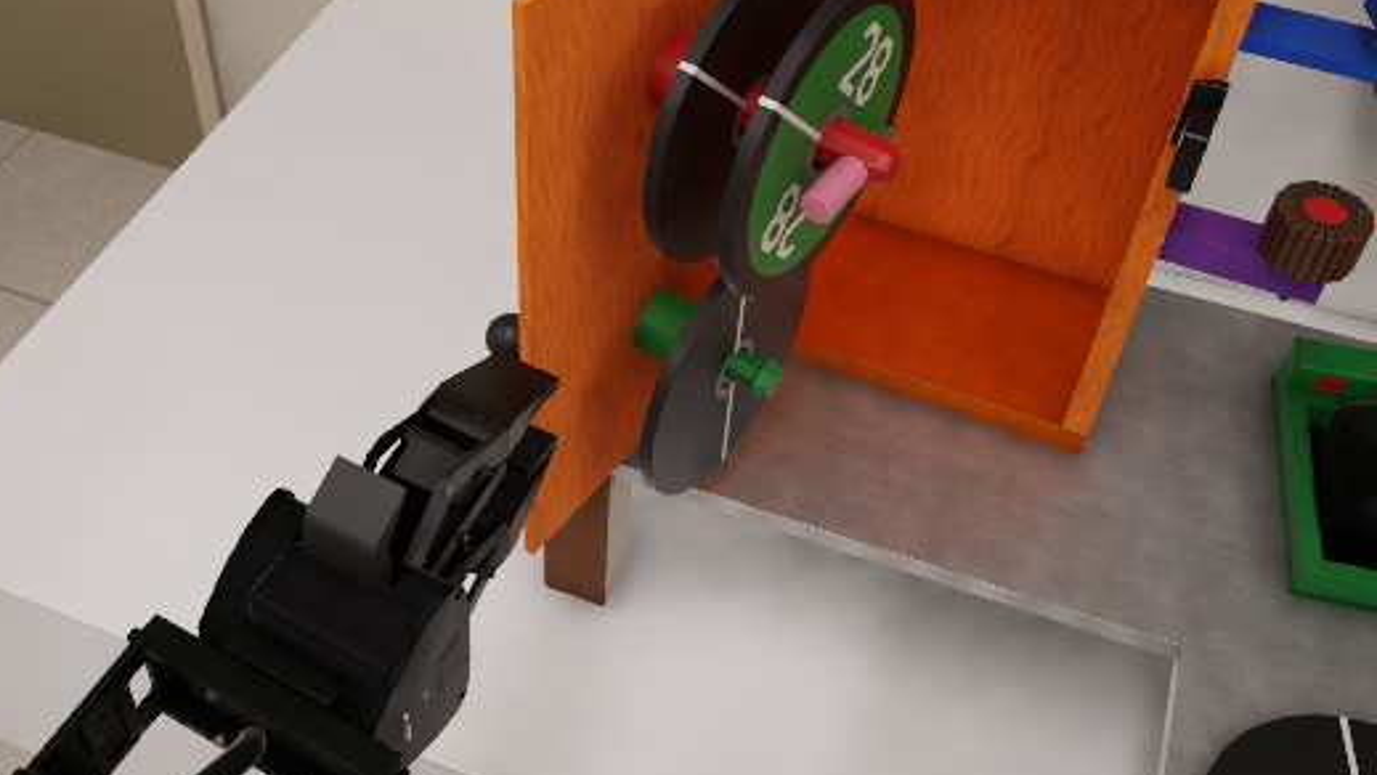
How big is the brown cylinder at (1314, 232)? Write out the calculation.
Real span: about 4.8 cm
Edge pixels: (1292, 278), (1338, 186)
Apparent span = sqrt((1338 - 1292)^2 + (278 - 186)^2) = 103 px
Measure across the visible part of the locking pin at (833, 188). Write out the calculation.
Real span: about 3.1 cm
Edge pixels: (806, 216), (860, 162)
Apparent span = sqrt((860 - 806)^2 + (216 - 162)^2) = 76 px
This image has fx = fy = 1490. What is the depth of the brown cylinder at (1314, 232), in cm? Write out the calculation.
Distance = focal length * real span / apparent span = 1490 * 4.8 / 103 = 69.4 cm
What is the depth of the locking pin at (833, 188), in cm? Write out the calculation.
Distance = focal length * real span / apparent span = 1490 * 3.1 / 76 = 60.8 cm
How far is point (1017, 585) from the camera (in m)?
0.743
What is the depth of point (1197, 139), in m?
0.608
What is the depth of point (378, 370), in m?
1.054
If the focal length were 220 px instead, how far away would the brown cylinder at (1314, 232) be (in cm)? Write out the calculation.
Distance = focal length * real span / apparent span = 220 * 4.8 / 103 = 10.3 cm
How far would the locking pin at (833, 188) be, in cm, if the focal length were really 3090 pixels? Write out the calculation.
Distance = focal length * real span / apparent span = 3090 * 3.1 / 76 = 126.0 cm
